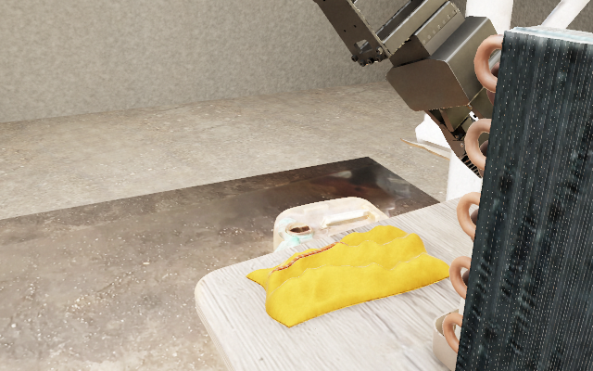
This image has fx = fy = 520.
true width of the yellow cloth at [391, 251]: 2.3 inches.
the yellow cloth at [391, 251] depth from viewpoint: 18.1 inches.
